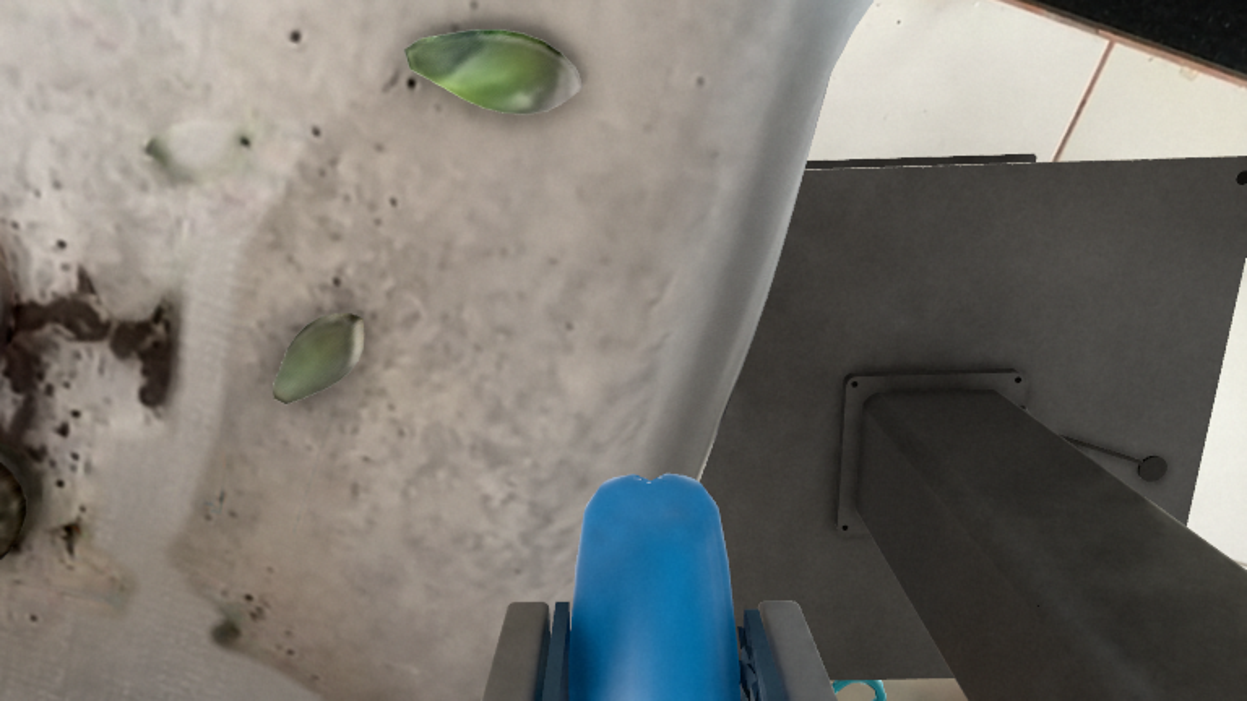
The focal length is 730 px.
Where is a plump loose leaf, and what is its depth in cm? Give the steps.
Location: (507, 81)
Edges: (404, 53), (582, 85)
Apparent span = √((582 − 404)² + (85 − 53)²) = 181 px
Physical span ≈ 3.8 cm
Distance from the camera = focal length × physical span / apparent span = 730 × 3.8 / 181 = 15.3 cm
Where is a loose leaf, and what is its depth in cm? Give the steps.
Location: (310, 348)
Edges: (295, 335), (340, 381)
Apparent span = √((340 − 295)² + (381 − 335)²) = 64 px
Physical span ≈ 1.5 cm
Distance from the camera = focal length × physical span / apparent span = 730 × 1.5 / 64 = 17.1 cm
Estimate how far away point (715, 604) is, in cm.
9.9
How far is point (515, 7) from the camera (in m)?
0.154
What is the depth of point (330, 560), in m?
0.197
